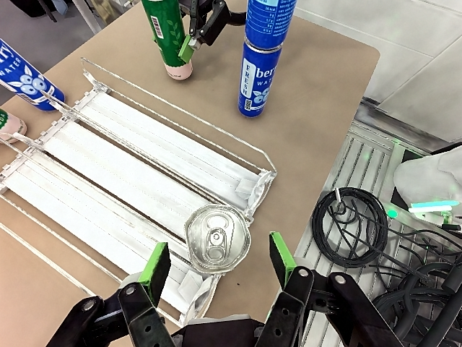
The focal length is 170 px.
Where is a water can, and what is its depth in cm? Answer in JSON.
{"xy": [264, 65], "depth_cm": 22.9}
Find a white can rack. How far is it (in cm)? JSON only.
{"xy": [172, 207], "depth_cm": 26.6}
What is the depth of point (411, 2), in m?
0.946
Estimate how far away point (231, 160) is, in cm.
30.6
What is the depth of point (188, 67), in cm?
33.9
